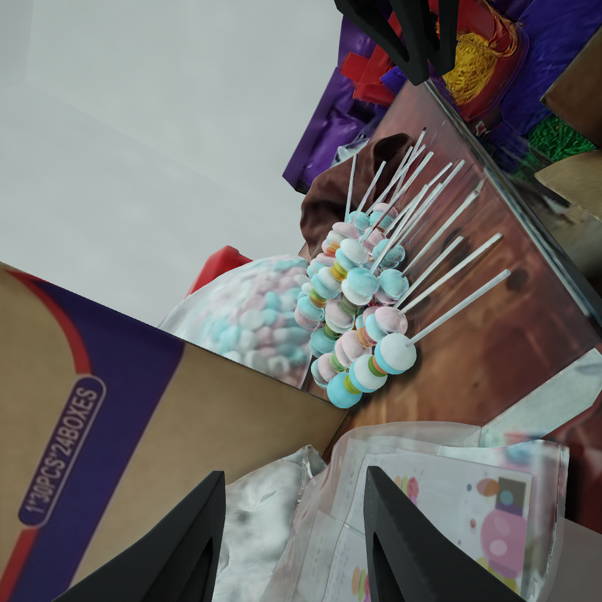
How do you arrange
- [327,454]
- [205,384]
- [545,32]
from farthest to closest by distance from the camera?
[545,32] > [327,454] > [205,384]

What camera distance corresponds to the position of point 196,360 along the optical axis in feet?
1.048

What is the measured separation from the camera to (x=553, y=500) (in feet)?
0.495

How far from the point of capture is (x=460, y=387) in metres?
0.239

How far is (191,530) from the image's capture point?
0.255ft

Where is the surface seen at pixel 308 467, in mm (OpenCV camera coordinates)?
(6, 133, 340)

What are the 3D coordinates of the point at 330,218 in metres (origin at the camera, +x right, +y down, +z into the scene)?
(0.039, -0.110, 0.568)

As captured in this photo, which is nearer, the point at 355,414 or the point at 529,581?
the point at 529,581

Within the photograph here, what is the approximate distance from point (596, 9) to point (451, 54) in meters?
1.257

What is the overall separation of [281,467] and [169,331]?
35.8 cm

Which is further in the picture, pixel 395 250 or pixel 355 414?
pixel 395 250

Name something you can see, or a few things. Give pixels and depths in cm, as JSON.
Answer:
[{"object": "candy skewer", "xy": [344, 308], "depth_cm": 35.5}]

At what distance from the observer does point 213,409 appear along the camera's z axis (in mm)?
332

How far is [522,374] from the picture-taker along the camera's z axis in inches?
7.97

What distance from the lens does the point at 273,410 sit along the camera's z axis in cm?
33.9

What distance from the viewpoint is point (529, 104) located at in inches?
47.50

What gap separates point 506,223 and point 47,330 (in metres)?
0.317

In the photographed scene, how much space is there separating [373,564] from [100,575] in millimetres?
56
